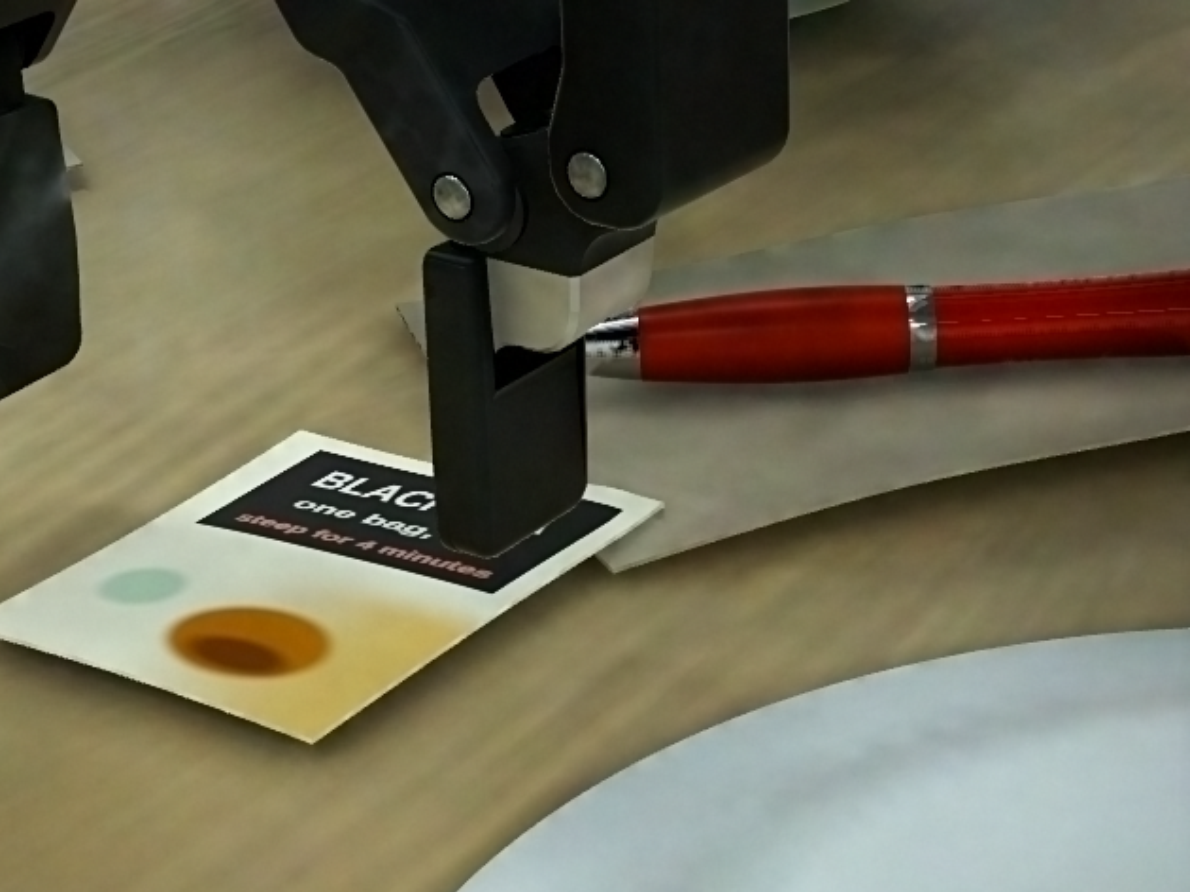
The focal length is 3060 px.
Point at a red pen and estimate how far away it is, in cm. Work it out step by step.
Location: (682, 343)
Edges: (885, 285), (891, 375)
Span in pixels = √((891 − 885)² + (375 − 285)²) = 90 px
Actual span ≈ 1.2 cm
Distance from the camera = focal length × actual span / span in pixels = 3060 × 1.2 / 90 = 40.8 cm
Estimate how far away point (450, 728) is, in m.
0.353
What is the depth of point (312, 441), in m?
0.418
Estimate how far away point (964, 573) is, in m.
0.378
